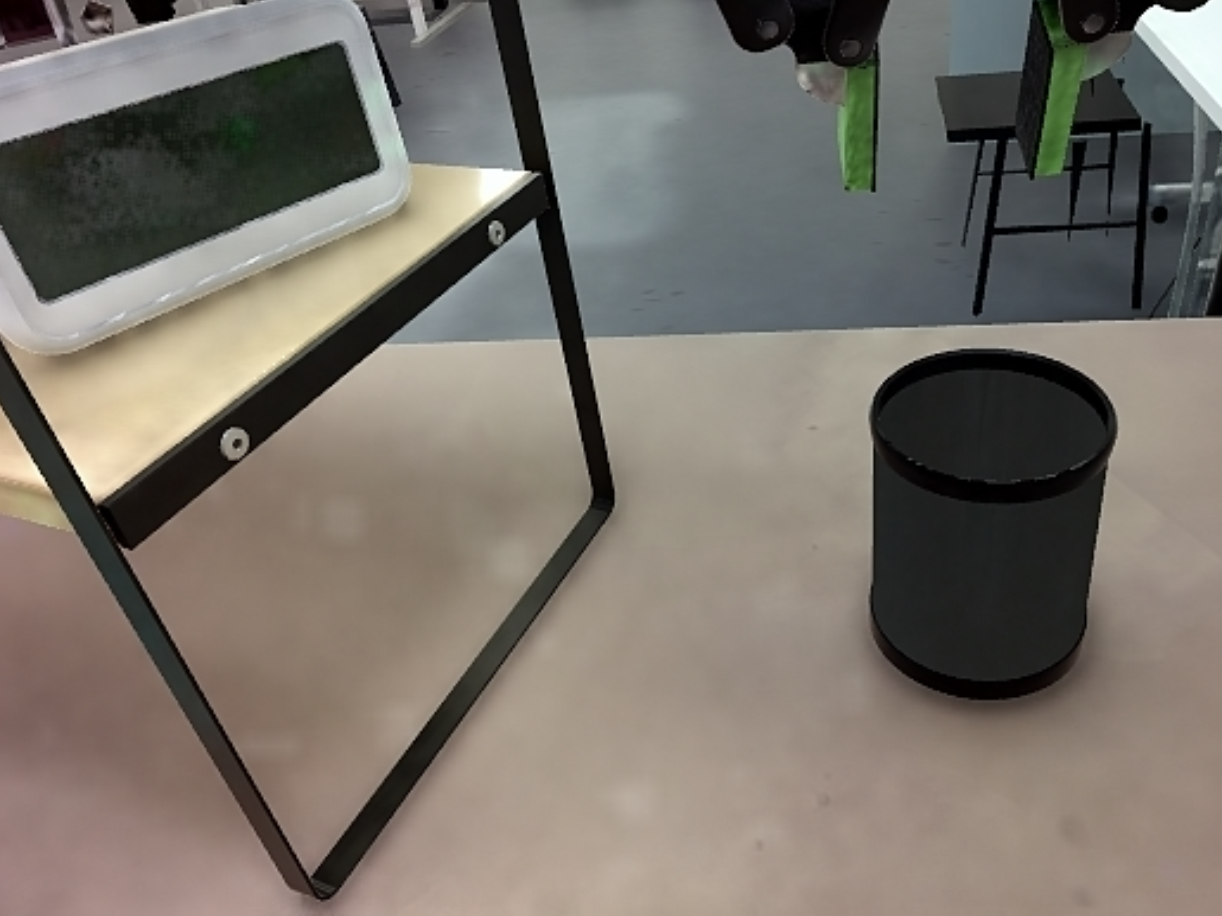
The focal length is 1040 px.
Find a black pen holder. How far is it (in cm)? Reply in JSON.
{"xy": [1004, 485], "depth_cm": 31.3}
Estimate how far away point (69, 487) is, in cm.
22.9
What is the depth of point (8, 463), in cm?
25.4
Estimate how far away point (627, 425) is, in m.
0.529
